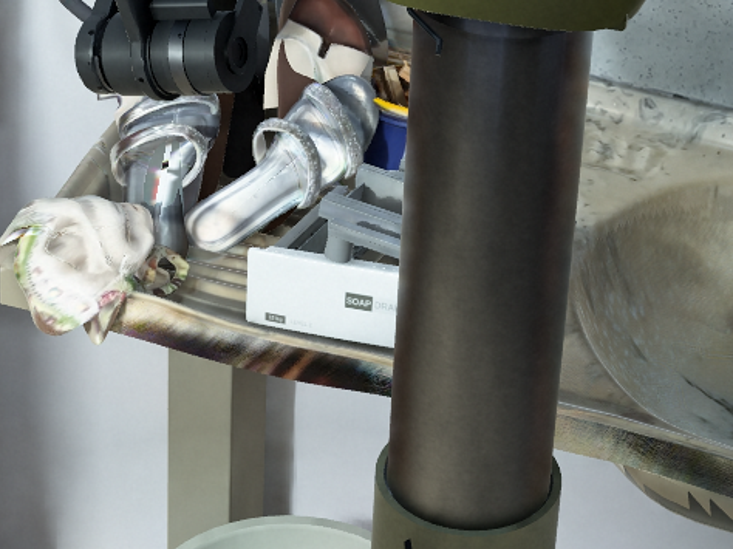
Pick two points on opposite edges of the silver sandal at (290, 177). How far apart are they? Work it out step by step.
Physical size ≈ 9.0 cm
Opposite edges: (253, 132), (312, 204)
Size in the image = √((312 − 253)² + (204 − 132)²) = 93 px
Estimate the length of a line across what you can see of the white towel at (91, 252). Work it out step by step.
Physical size ≈ 13.9 cm
Opposite edges: (27, 301), (148, 211)
Size in the image = √((148 − 27)² + (301 − 211)²) = 151 px
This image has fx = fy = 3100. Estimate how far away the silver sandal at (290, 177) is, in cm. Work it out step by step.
Distance = focal length × physical size / size in the image = 3100 × 9.0 / 93 = 300.0 cm
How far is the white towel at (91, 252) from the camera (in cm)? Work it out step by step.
Distance = focal length × physical size / size in the image = 3100 × 13.9 / 151 = 285.4 cm
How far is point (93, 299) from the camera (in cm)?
285.2
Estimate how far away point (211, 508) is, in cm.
353.1
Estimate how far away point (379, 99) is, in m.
3.069
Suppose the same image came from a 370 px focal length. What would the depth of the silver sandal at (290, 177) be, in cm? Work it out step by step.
Distance = focal length × physical size / size in the image = 370 × 9.0 / 93 = 35.8 cm
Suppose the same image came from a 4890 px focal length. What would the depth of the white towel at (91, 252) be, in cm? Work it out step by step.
Distance = focal length × physical size / size in the image = 4890 × 13.9 / 151 = 450.1 cm
